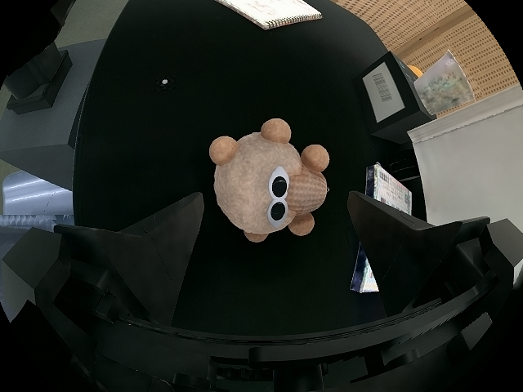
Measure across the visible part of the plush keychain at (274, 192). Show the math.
True size ≈ 6.5 cm
Endpoints: (264, 123), (280, 230)
Apparent size = √((280 - 264)² + (230 - 123)²) = 108 px
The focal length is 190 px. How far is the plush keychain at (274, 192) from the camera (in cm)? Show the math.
Depth = focal length × true size / apparent size = 190 × 6.5 / 108 = 11.4 cm
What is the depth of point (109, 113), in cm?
11.8
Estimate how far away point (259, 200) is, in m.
0.107
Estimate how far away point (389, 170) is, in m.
0.245
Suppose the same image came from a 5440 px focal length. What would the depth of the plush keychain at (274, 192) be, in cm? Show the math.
Depth = focal length × true size / apparent size = 5440 × 6.5 / 108 = 327.4 cm
